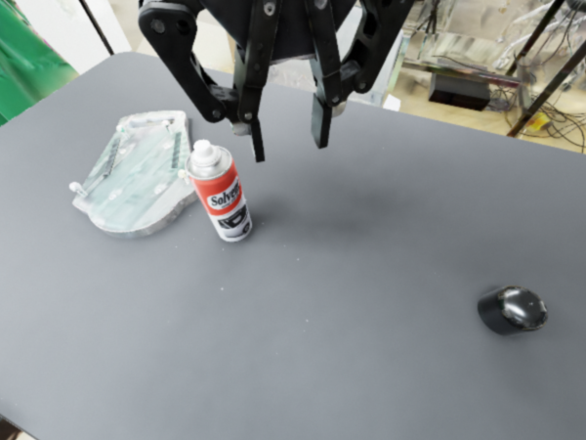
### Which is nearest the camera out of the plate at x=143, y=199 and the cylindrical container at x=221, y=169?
The cylindrical container, by the look of it.

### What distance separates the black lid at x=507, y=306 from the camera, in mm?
285 mm, roughly.

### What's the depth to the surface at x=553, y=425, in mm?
It's 265 mm away.

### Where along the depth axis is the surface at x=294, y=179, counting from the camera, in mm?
It's about 447 mm away.

